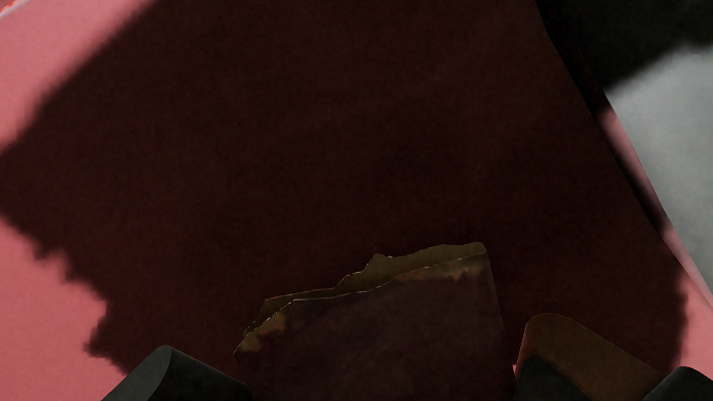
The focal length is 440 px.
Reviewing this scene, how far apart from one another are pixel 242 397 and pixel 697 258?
0.138m

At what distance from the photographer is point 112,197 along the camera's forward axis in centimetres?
14.3

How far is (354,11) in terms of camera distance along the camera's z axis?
11.4 cm

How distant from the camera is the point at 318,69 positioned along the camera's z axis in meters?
0.121

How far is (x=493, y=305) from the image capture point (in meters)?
0.107

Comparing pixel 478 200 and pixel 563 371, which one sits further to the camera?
pixel 478 200

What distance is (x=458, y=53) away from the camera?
0.114m

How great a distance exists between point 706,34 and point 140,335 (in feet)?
0.658

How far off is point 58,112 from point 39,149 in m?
0.015

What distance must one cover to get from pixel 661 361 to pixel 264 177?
0.136m

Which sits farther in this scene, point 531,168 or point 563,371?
point 531,168

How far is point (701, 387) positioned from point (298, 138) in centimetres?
11.0

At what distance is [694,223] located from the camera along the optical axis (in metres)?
0.132

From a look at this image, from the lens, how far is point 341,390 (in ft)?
0.346

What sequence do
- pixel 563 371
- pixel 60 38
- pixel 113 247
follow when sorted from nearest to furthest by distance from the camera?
pixel 563 371, pixel 60 38, pixel 113 247

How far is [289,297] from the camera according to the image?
0.104 meters

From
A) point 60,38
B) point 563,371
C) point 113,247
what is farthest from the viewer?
point 113,247

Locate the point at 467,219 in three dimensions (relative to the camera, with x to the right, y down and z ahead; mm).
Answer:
(33, 6, 131)

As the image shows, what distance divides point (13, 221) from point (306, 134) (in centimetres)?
10.2

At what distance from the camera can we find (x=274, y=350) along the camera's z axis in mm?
99

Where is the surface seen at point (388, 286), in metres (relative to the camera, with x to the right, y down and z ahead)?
(0.007, 0.019, 0.100)

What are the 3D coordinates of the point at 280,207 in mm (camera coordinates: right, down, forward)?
(-23, 2, 138)

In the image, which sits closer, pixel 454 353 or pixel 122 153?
pixel 454 353
